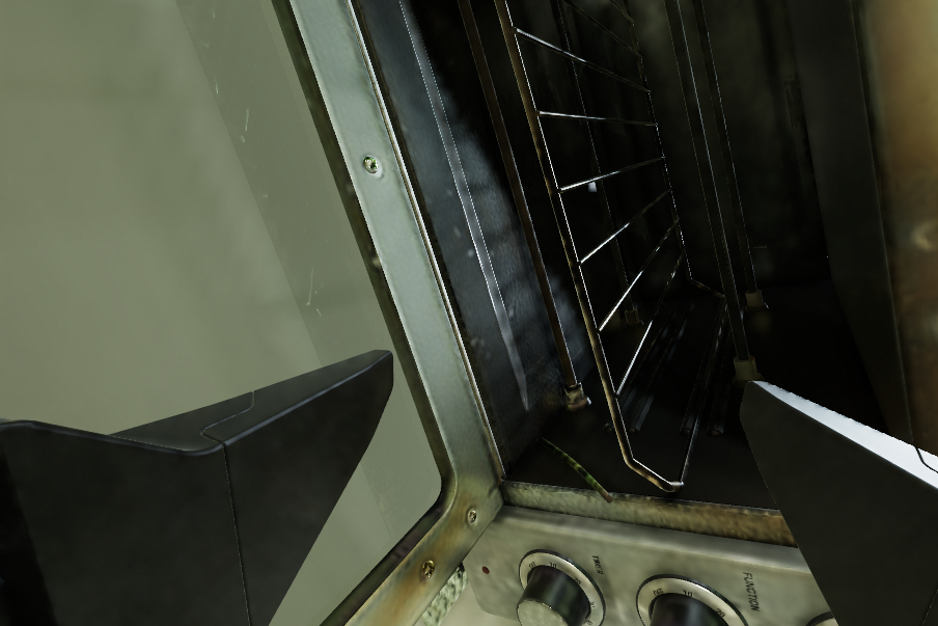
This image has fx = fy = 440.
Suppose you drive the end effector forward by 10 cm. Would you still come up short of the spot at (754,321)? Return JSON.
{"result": true}
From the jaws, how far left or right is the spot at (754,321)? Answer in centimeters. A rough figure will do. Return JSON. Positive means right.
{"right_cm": 15}
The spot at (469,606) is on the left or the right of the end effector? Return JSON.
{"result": "left"}
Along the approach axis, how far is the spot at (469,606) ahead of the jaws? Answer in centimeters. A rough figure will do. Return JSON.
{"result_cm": 12}
